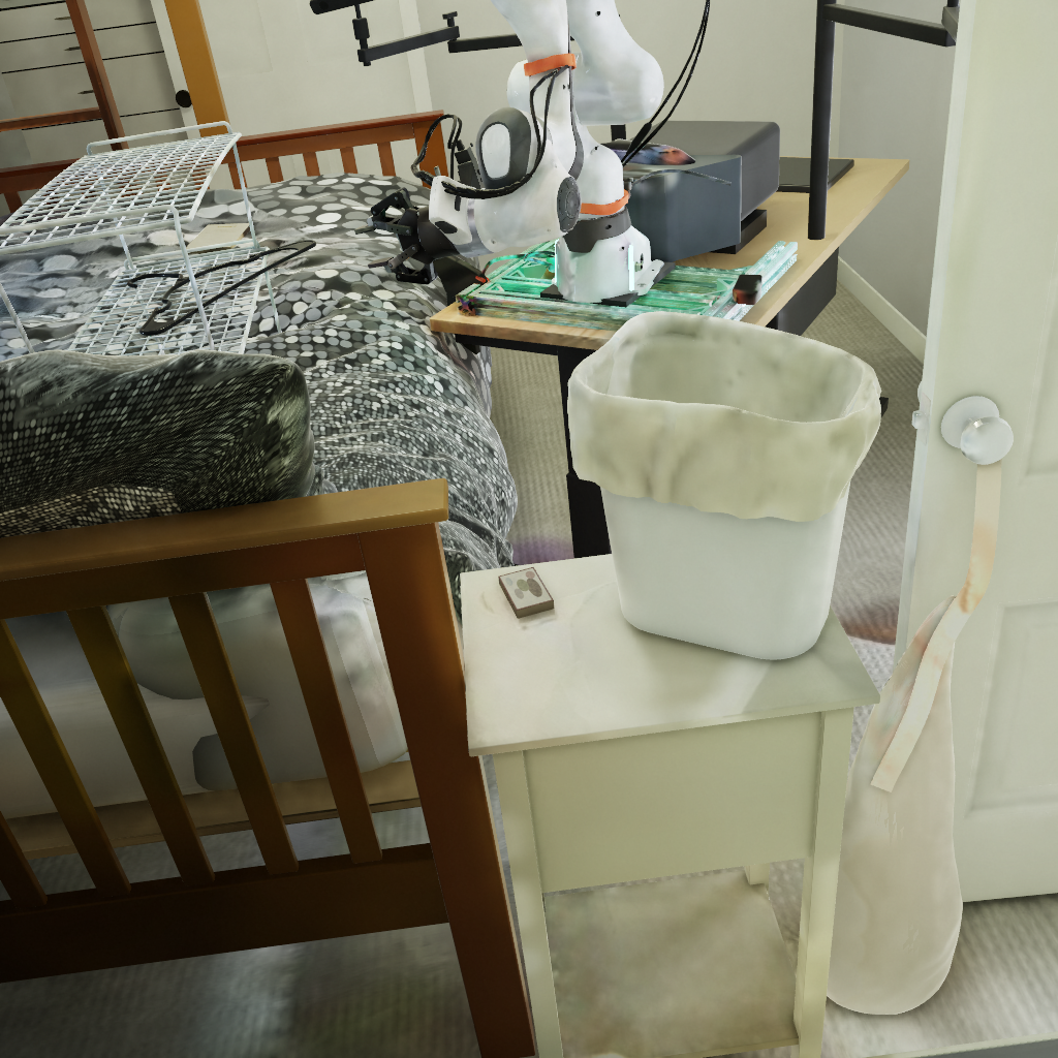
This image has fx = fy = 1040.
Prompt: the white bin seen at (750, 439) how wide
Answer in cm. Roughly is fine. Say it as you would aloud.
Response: Twenty-seven centimetres.

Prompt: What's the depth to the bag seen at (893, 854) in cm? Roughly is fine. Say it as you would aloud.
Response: One hundred twenty-seven centimetres.

